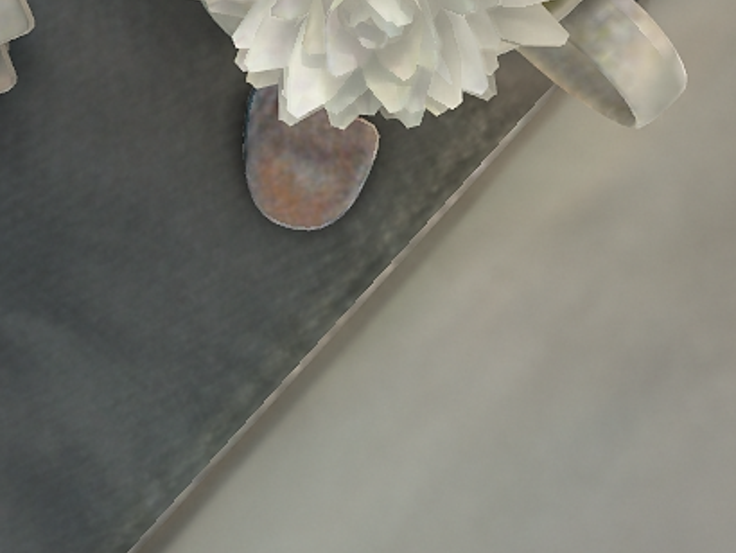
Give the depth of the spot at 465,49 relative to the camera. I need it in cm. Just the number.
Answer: 22.4
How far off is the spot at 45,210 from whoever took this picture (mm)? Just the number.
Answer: 495
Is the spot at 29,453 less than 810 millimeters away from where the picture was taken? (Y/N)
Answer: Y
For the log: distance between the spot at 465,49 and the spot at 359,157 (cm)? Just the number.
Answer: 28.4
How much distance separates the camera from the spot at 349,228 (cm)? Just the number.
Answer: 51.8
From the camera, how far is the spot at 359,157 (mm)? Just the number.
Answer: 507
